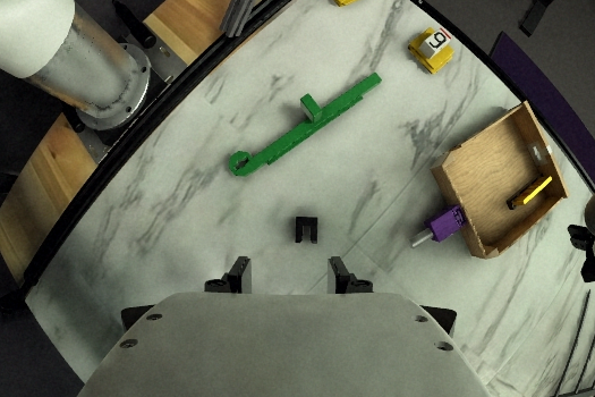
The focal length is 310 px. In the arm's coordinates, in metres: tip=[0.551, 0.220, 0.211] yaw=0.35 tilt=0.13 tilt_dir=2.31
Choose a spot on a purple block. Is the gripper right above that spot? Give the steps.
Purple block: pixel (443, 219)
Going straight down, the gripper lands at: (297, 247)
Offset right in the picture ≈ 0.164 m
Offset up in the picture ≈ 0.029 m
Picture right, in the arm's axes = (cos(yaw), sin(yaw)) = (cos(0.35), sin(0.35)) = (0.939, 0.343)
Picture up, in the arm's axes = (-sin(yaw), cos(yaw)) = (-0.343, 0.939)
Move = offset right · picture right + offset up · picture up = 0.164 · (0.939, 0.343) + 0.029 · (-0.343, 0.939) = (0.144, 0.083) m
Goal = tip + move = (0.551, 0.220) + (0.144, 0.083) = (0.695, 0.303) m
Length of the move = √(0.144² + 0.083²) = 0.166 m
Lined up (within 0.02 m)? 0.166 ≥ 0.02, so no
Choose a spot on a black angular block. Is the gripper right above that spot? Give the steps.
Black angular block: pixel (314, 235)
Going straight down, the gripper lands at: (297, 247)
Offset right in the picture ≈ 0.019 m
Offset up in the picture ≈ 0.015 m
Picture right, in the arm's axes = (cos(yaw), sin(yaw)) = (cos(0.35), sin(0.35)) = (0.939, 0.343)
Picture up, in the arm's axes = (-sin(yaw), cos(yaw)) = (-0.343, 0.939)
Move = offset right · picture right + offset up · picture up = 0.019 · (0.939, 0.343) + 0.015 · (-0.343, 0.939) = (0.013, 0.021) m
Goal = tip + move = (0.551, 0.220) + (0.013, 0.021) = (0.564, 0.241) m
Length of the move = √(0.013² + 0.021²) = 0.025 m
Lined up (within 0.02 m)? 0.025 ≥ 0.02, so no
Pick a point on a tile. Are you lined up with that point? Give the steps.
Tile: pixel (427, 43)
Going straight down, the gripper lands at: (297, 247)
Offset right in the picture ≈ 0.163 m
Offset up in the picture ≈ 0.240 m
Picture right, in the arm's axes = (cos(yaw), sin(yaw)) = (cos(0.35), sin(0.35)) = (0.939, 0.343)
Picture up, in the arm's axes = (-sin(yaw), cos(yaw)) = (-0.343, 0.939)
Move = offset right · picture right + offset up · picture up = 0.163 · (0.939, 0.343) + 0.240 · (-0.343, 0.939) = (0.071, 0.281) m
Goal = tip + move = (0.551, 0.220) + (0.071, 0.281) = (0.622, 0.501) m
Length of the move = √(0.071² + 0.281²) = 0.290 m
Lined up (within 0.02 m)? 0.290 ≥ 0.02, so no
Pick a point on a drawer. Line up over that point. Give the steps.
Drawer: pixel (487, 159)
Going straight down, the gripper lands at: (297, 247)
Offset right in the picture ≈ 0.246 m
Offset up in the picture ≈ 0.100 m
Picture right, in the arm's axes = (cos(yaw), sin(yaw)) = (cos(0.35), sin(0.35)) = (0.939, 0.343)
Picture up, in the arm's axes = (-sin(yaw), cos(yaw)) = (-0.343, 0.939)
Move = offset right · picture right + offset up · picture up = 0.246 · (0.939, 0.343) + 0.100 · (-0.343, 0.939) = (0.197, 0.178) m
Goal = tip + move = (0.551, 0.220) + (0.197, 0.178) = (0.748, 0.398) m
Length of the move = √(0.197² + 0.178²) = 0.266 m
Lined up before the move (within 0.02 m)? 0.266 ≥ 0.02, so no
